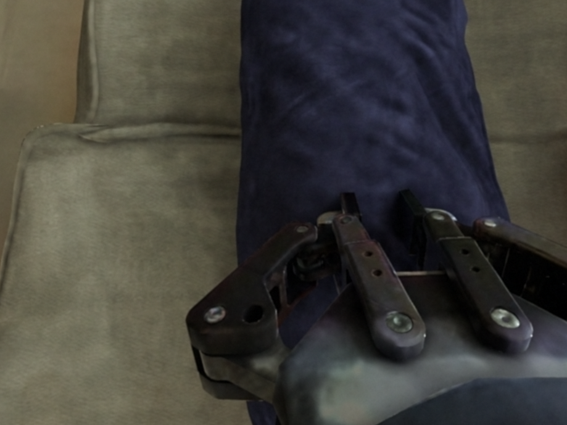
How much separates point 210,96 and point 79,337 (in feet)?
0.83

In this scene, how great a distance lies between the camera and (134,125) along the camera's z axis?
12.69 inches

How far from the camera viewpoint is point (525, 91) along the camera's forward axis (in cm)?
29.2

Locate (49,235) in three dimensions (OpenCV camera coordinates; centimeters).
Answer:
(-20.7, 1.9, 31.1)

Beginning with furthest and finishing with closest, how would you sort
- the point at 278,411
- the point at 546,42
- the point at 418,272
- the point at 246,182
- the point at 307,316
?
the point at 546,42
the point at 246,182
the point at 307,316
the point at 418,272
the point at 278,411

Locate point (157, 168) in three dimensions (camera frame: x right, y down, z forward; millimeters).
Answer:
(-121, -45, 321)

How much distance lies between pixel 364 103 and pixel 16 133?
0.99 meters

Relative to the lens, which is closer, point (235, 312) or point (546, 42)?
point (235, 312)

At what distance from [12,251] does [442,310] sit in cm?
37.0

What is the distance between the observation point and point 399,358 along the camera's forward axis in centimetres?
7.0

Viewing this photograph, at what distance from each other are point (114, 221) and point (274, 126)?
0.641 ft

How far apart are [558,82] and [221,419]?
450 millimetres

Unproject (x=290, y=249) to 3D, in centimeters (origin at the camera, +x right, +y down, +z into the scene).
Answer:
(0.4, 1.2, 11.1)

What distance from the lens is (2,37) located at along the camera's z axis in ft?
2.89

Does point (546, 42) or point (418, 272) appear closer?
point (418, 272)

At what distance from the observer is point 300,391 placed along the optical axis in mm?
69

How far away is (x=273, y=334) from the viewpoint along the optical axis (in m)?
0.09

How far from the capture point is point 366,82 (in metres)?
0.17

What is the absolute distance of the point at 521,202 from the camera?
0.29m

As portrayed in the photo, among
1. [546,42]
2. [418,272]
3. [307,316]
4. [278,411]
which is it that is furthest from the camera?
[546,42]

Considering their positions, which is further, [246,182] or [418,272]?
[246,182]

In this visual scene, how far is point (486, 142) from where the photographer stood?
0.631ft

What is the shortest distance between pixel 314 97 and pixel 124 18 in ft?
0.96
